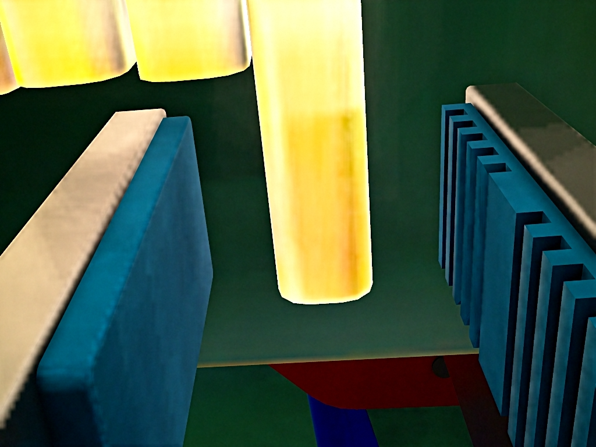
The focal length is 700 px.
Query: Which is the more distant of pixel <146, 110> and pixel <55, 398>? Answer in a sentence.
Result: Of the two, pixel <146, 110> and pixel <55, 398>, the farther is pixel <146, 110>.
Query: distance camera the long rectangular housing seen at <305, 80>
A rough figure will do. Answer in a sentence.
Result: The camera is separated from the long rectangular housing seen at <305, 80> by 7 cm.
Query: By what amount is pixel <13, 87> deeper than pixel <554, 393>? A rough figure will do. Answer in a sentence.
Result: The depth gap between pixel <554, 393> and the farther pixel <13, 87> is 3 cm.
Query: depth of pixel <163, 141>
A rough figure will do. Answer in a sentence.
Result: The photo places pixel <163, 141> at a depth of 7 cm.
